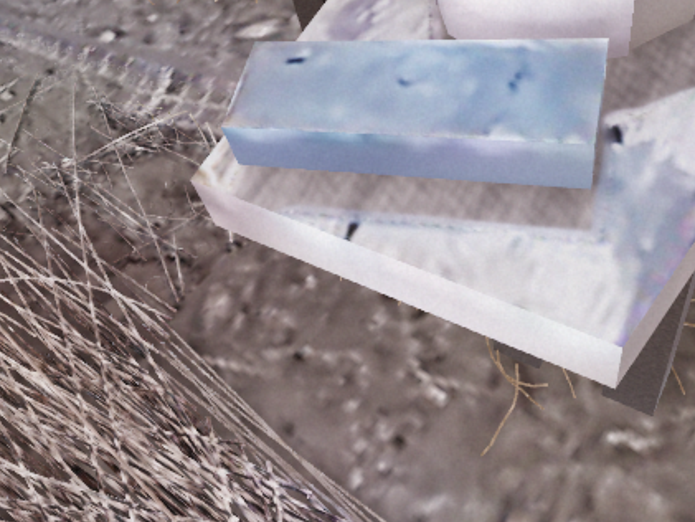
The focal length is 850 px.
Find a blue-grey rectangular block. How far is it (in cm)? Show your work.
Location: (484, 118)
Edge pixels: (236, 88), (600, 114)
Size in pixels = √((600 − 236)² + (114 − 88)²) = 365 px
True size ≈ 13.3 cm
Distance from the camera = focal length × true size ÷ size in pixels = 850 × 13.3 ÷ 365 = 31.0 cm
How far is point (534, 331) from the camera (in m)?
0.282
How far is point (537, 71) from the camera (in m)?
0.293
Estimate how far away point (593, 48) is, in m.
0.292
